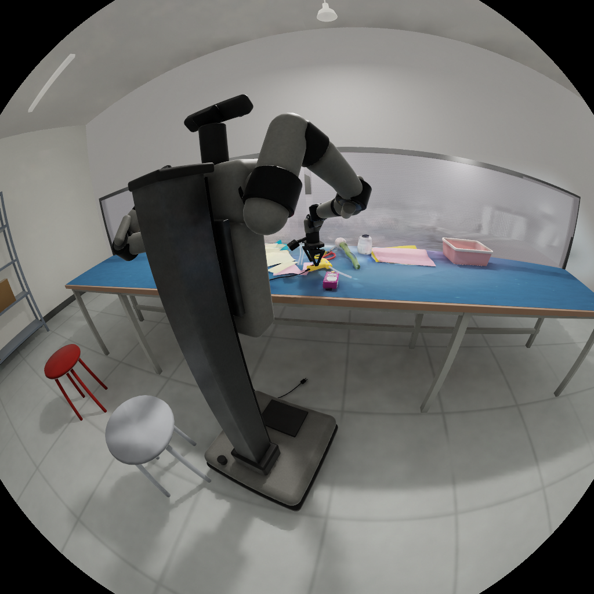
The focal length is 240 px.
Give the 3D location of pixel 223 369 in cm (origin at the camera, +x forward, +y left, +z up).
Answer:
(50.9, 16.6, -16.5)

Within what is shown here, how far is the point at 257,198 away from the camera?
1.177 feet

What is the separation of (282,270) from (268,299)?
20.31 inches

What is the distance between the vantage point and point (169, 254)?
0.353m

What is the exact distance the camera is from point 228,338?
0.513m

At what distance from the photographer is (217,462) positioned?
82.0 centimetres

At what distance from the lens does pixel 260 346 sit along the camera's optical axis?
1763 millimetres

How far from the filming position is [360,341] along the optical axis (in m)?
1.729

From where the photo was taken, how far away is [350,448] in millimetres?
1017

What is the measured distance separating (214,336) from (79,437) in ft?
5.289

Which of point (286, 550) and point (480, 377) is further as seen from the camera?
point (480, 377)

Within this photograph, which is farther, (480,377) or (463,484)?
(480,377)

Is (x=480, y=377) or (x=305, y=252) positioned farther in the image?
(x=480, y=377)

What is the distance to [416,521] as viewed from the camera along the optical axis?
24.37 inches

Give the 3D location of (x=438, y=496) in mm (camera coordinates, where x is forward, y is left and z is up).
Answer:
(692, -649, -918)

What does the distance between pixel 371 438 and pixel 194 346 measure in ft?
3.446

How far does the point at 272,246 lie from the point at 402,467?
137.0 centimetres
